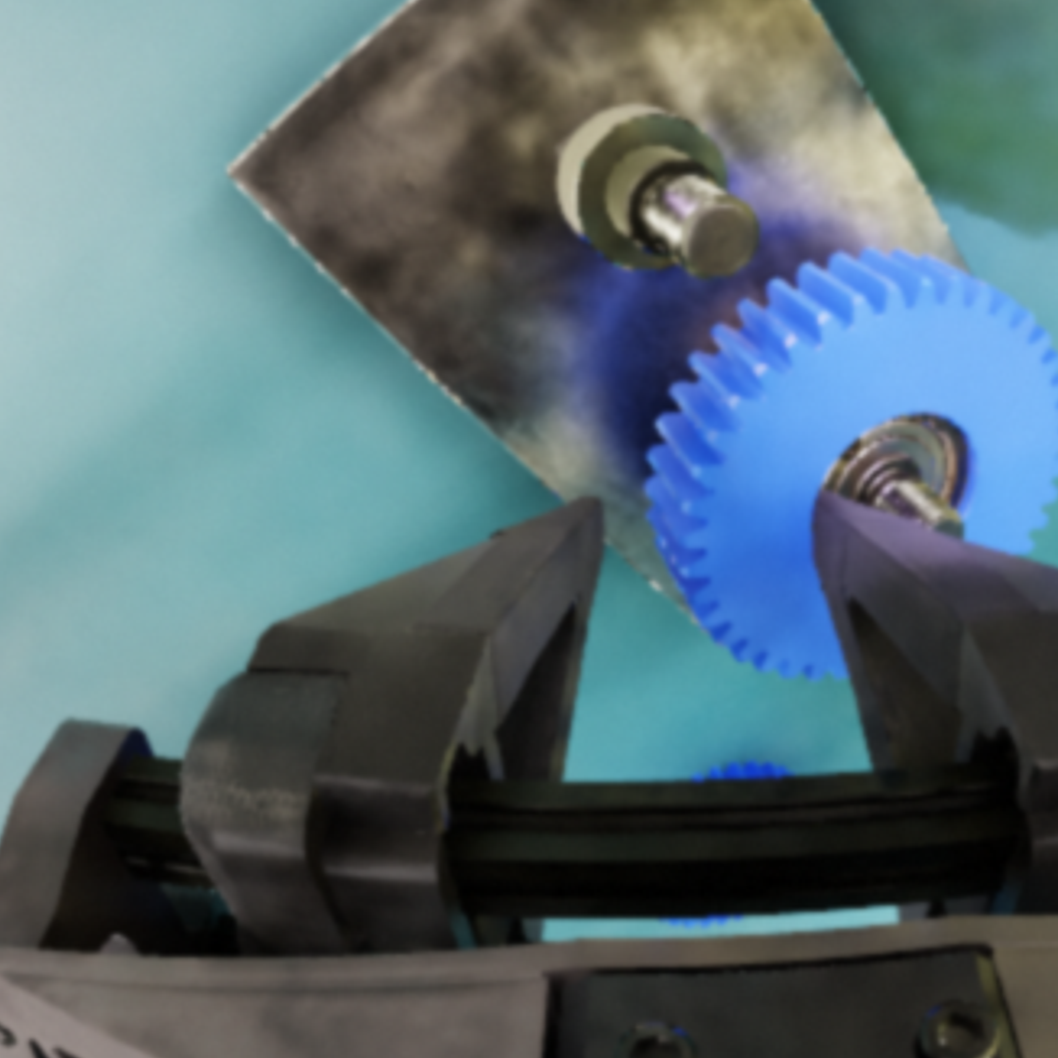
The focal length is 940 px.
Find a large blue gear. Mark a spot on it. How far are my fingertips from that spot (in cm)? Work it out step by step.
Where the fingertips would meet: pixel (706, 533), depth ≈ 16.4 cm
Large blue gear: pixel (767, 433), depth ≈ 15.1 cm
Forward = object depth − fingertip depth = 15.1 − 16.4 = -1.3 cm
Right of the fingertips ≈ 0.9 cm
Down from the fingertips ≈ -1.8 cm
Straight-line distance = √(forward² + right² + down²) = √((-1.3)² + 0.9² + (-1.8)²) = 2.4 cm
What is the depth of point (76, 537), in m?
0.183
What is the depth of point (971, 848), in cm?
7.8
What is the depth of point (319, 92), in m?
0.142
